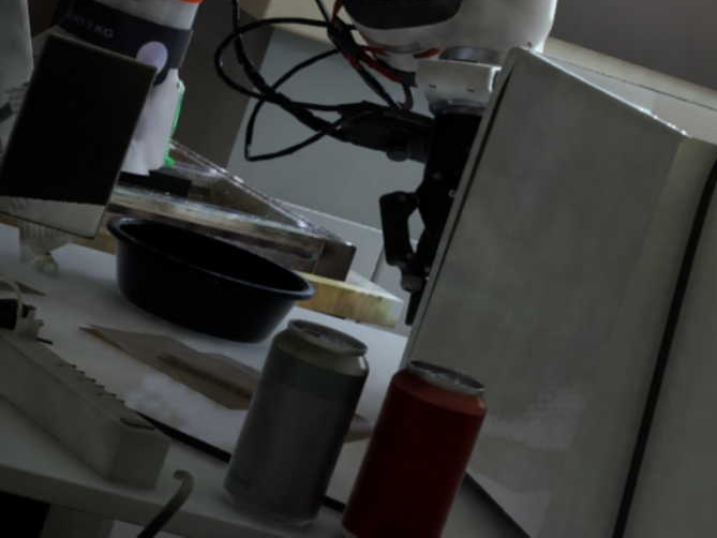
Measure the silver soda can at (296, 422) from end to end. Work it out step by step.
True span ≈ 13.4 cm
Endpoints: (263, 518), (330, 328)
Span in the image = √((330 − 263)² + (518 − 328)²) = 201 px
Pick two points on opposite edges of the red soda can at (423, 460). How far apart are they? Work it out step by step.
True span ≈ 6.5 cm
Endpoints: (368, 441), (463, 475)
Span in the image = √((463 − 368)² + (475 − 441)²) = 101 px
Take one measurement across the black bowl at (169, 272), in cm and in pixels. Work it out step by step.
True span ≈ 15.0 cm
Endpoints: (115, 254), (289, 312)
Span in the image = √((289 − 115)² + (312 − 254)²) = 183 px
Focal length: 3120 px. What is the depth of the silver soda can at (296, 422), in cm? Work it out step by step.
Distance = focal length × true span / span in the image = 3120 × 13.4 / 201 = 208.0 cm
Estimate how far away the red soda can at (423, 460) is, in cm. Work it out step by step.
Distance = focal length × true span / span in the image = 3120 × 6.5 / 101 = 200.8 cm
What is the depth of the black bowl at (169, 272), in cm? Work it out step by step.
Distance = focal length × true span / span in the image = 3120 × 15.0 / 183 = 255.7 cm
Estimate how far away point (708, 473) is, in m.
2.146
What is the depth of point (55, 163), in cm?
186.7
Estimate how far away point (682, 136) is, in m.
2.092
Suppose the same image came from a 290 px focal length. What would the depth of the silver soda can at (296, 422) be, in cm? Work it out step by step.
Distance = focal length × true span / span in the image = 290 × 13.4 / 201 = 19.3 cm
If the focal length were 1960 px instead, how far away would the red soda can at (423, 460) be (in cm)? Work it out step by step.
Distance = focal length × true span / span in the image = 1960 × 6.5 / 101 = 126.1 cm
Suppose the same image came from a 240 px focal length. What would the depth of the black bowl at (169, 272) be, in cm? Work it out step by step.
Distance = focal length × true span / span in the image = 240 × 15.0 / 183 = 19.7 cm
